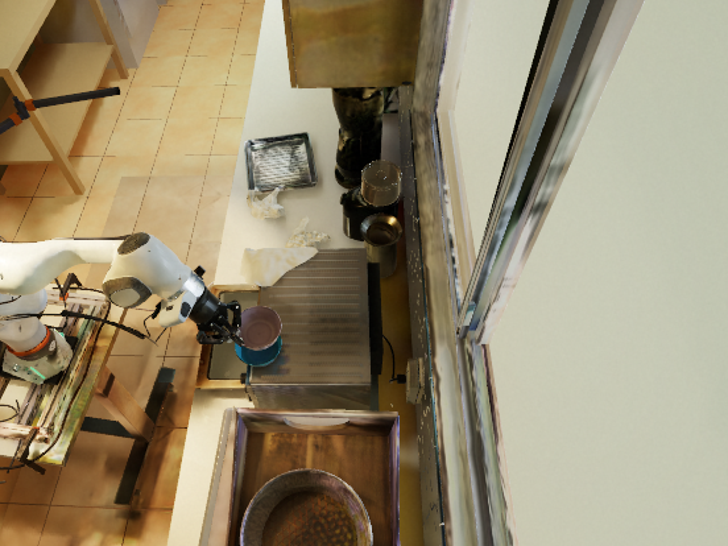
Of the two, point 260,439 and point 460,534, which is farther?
point 260,439

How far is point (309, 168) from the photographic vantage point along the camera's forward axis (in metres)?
2.06

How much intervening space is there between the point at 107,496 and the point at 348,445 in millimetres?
1631

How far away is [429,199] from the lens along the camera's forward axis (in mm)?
1549

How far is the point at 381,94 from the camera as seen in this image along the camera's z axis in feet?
5.59

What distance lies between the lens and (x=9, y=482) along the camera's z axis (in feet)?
7.46

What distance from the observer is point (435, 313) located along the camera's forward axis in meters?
1.34

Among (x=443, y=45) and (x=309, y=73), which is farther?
(x=309, y=73)

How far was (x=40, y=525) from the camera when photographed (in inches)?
85.76

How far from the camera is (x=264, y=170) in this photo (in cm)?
204.8

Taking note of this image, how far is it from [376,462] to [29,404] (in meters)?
1.19

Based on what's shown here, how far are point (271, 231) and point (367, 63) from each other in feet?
2.12

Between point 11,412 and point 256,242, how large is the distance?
971mm

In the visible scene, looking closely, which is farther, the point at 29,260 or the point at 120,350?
the point at 120,350

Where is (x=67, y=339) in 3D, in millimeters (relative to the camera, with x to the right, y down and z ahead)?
(-997, 225, 1751)

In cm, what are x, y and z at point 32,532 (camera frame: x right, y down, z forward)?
(-139.2, 109.1, 216.3)

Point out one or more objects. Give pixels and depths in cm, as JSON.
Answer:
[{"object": "coffee grinder", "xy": [380, 177], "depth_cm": 168.3}, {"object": "crumpled white paper", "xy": [257, 206], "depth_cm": 193.7}, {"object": "dark appliance", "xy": [364, 145], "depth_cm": 185.2}, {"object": "rectangular ridged tray", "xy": [269, 170], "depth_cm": 204.8}, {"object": "baking tray", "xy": [309, 157], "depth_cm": 210.9}]

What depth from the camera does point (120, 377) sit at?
2.56 meters
